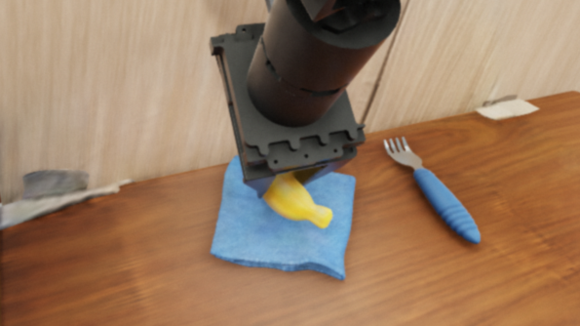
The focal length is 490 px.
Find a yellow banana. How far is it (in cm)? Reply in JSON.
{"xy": [290, 190], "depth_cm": 36.2}
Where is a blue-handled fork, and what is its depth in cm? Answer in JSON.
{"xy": [454, 212], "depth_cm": 40.1}
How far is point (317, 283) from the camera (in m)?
0.351
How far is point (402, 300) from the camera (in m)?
0.343
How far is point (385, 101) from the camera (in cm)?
50.9
